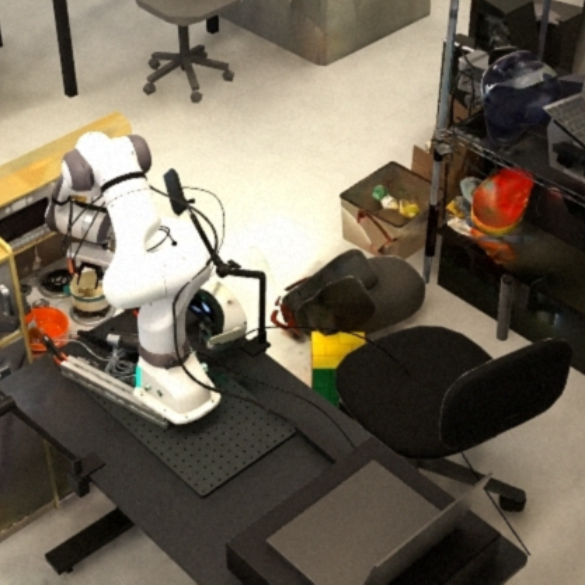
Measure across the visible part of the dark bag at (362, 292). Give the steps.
Real size ≈ 46.8 cm
Endpoints: (291, 283), (423, 300)
Apparent size = √((423 − 291)² + (300 − 283)²) = 133 px
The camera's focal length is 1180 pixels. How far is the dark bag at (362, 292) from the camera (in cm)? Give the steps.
Depth = focal length × real size ÷ apparent size = 1180 × 46.8 ÷ 133 = 415.2 cm
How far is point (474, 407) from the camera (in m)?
2.852
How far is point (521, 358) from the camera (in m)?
2.840
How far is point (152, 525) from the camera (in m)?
2.655
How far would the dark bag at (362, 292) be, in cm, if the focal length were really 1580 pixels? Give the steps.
Depth = focal length × real size ÷ apparent size = 1580 × 46.8 ÷ 133 = 556.0 cm
